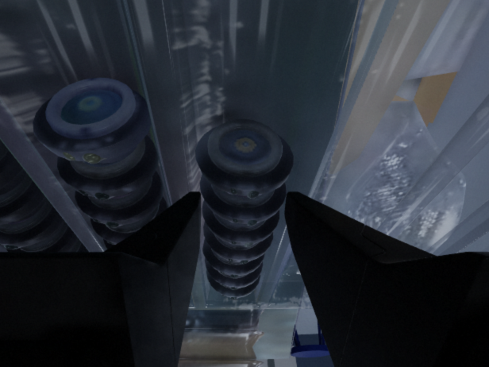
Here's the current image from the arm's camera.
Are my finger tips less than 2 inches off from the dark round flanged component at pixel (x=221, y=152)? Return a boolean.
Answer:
True
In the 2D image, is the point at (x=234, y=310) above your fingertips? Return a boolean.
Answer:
False
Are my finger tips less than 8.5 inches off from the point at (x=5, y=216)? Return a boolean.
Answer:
True
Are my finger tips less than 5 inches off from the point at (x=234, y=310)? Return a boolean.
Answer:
False
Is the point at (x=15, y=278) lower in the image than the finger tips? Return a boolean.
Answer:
True
